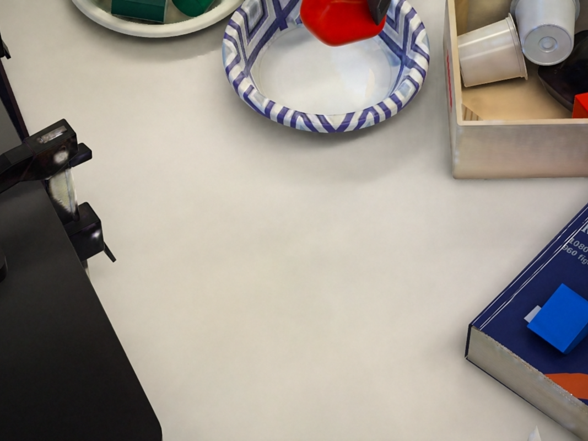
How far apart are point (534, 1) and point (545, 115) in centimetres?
8.2

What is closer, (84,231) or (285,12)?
(84,231)

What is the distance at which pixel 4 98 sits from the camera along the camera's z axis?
256.8 cm

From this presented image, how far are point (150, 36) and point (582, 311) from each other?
40.8cm

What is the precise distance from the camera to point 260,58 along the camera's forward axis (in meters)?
1.60

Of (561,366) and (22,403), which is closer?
(22,403)

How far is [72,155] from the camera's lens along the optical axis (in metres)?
1.33

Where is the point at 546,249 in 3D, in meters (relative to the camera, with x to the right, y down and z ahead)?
(0.168, 0.020, 1.447)

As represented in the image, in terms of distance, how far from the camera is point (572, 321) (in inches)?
54.80

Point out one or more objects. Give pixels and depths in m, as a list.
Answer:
- blue block [561,310]: 1.396 m
- coffee pod [503,50]: 1.554 m

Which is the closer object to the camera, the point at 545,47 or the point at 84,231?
the point at 84,231

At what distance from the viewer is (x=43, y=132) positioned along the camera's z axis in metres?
1.32

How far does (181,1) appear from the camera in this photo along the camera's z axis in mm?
1621

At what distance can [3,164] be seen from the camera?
1311mm

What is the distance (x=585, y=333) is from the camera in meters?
1.40

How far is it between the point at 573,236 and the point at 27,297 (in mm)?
378

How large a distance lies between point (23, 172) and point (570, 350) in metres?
0.37

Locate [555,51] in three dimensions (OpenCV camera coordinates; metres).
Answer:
(0.186, -0.120, 1.545)
